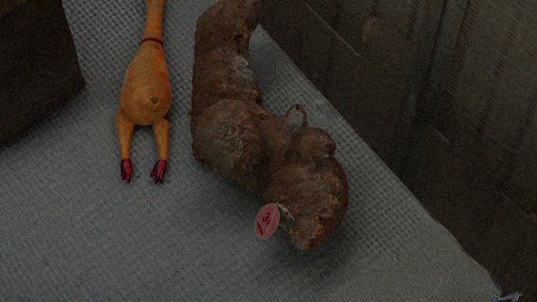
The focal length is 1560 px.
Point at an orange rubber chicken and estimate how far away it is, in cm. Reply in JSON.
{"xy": [139, 95], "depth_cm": 209.7}
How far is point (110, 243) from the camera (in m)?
2.067
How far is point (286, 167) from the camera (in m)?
2.009
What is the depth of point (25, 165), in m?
2.110
